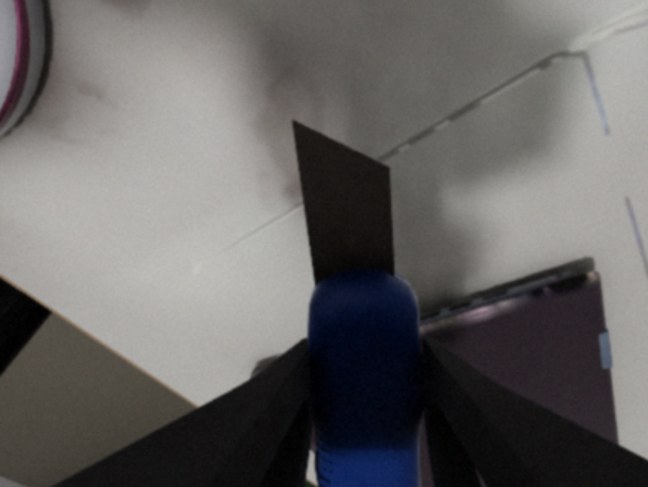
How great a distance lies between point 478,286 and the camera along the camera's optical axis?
25.2 cm

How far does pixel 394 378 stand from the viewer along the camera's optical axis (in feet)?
0.30

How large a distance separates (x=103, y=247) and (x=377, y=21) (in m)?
0.19

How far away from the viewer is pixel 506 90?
0.18m

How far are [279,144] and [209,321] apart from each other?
0.14m

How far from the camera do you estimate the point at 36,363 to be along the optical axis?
1512 millimetres

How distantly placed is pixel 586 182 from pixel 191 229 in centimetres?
22.0

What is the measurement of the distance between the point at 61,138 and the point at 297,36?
4.90 inches

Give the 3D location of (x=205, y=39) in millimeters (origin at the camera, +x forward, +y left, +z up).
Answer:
(175, 50, 88)

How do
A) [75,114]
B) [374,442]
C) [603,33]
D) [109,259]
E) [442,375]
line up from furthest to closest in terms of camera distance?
[109,259] → [75,114] → [603,33] → [374,442] → [442,375]

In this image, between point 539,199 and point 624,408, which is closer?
point 539,199

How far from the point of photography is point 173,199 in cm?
22.3

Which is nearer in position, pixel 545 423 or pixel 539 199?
pixel 545 423

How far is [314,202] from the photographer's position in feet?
0.27

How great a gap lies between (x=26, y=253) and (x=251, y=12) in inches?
7.43

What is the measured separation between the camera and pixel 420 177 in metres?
0.21

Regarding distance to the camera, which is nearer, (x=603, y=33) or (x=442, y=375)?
(x=442, y=375)

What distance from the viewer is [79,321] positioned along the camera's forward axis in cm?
28.0

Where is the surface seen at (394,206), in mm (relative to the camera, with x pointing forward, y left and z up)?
(220, -41, 21)

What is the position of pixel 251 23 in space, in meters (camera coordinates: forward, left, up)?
(0.170, 0.030, 0.093)

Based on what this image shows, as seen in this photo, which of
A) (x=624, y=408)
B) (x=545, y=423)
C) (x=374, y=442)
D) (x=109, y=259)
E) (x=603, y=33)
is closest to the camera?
(x=545, y=423)

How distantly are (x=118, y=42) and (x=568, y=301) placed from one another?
269 mm

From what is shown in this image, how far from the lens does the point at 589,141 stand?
192 mm
